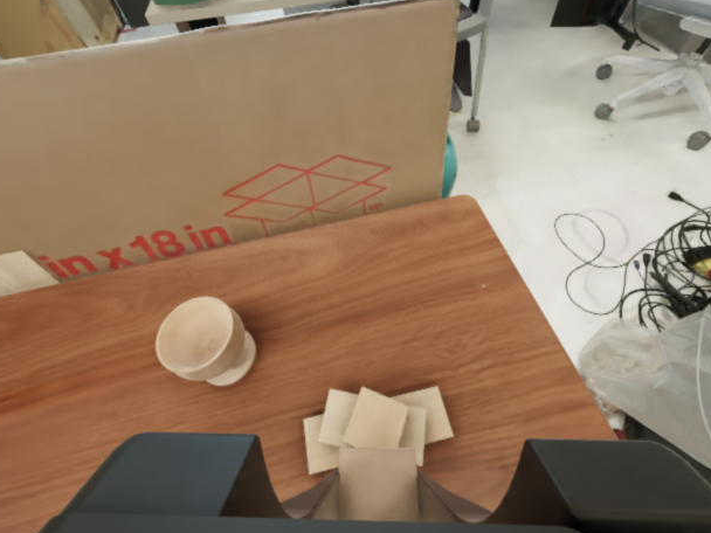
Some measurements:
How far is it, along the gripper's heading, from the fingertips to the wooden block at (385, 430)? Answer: Still 4.0 cm.
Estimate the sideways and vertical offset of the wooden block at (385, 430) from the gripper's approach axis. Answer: Move 0.7 cm right and 1.7 cm down.
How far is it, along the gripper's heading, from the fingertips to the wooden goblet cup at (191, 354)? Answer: Still 7.8 cm.
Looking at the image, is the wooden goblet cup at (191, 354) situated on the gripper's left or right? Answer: From what I can see, left.
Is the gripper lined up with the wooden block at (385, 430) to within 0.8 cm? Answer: no
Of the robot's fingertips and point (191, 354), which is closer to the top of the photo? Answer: Point (191, 354) is nearer the top of the photo than the robot's fingertips.
